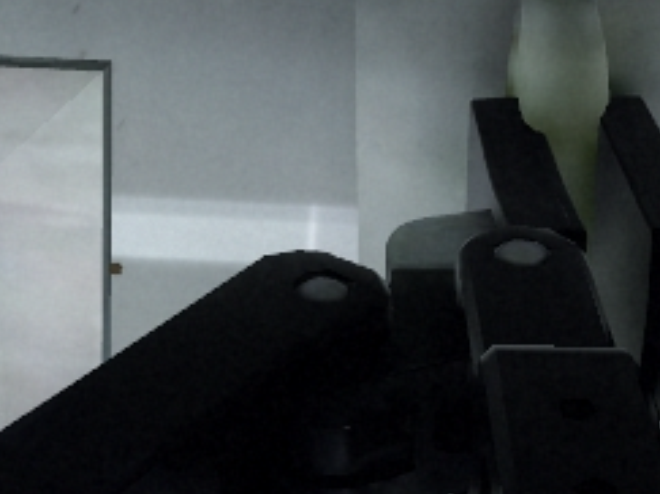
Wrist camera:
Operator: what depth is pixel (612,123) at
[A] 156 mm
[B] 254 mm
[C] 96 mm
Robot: [A] 156 mm
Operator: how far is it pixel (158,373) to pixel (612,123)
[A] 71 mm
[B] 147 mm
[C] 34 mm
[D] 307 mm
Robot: [A] 71 mm
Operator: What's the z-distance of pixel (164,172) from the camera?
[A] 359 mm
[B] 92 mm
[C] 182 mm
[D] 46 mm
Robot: [C] 182 mm
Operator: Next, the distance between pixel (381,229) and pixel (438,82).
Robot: 23 mm
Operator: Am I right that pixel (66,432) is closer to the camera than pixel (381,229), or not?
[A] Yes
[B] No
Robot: [A] Yes
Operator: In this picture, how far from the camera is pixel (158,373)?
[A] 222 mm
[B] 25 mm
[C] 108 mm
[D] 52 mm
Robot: [C] 108 mm
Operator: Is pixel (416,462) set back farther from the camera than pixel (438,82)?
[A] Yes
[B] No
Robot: [B] No
